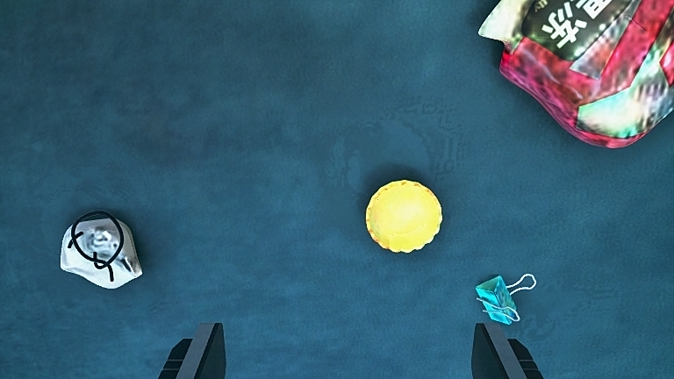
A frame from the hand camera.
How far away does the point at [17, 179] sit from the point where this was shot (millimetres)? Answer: 314 millimetres
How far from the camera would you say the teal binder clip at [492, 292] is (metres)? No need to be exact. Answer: 0.33 metres
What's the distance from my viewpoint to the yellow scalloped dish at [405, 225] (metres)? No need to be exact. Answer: 0.32 metres
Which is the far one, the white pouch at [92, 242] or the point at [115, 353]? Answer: the point at [115, 353]
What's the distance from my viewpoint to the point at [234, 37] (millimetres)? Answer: 286 millimetres
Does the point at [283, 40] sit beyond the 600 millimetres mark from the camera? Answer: no
